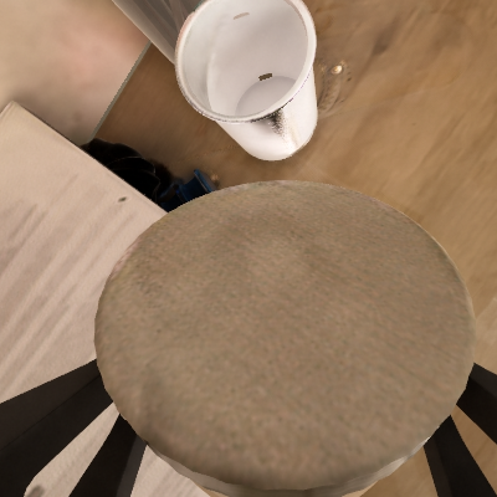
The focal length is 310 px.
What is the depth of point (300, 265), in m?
0.080
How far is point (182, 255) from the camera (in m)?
0.083
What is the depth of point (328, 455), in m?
0.049
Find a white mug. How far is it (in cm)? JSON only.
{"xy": [275, 55], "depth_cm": 24.0}
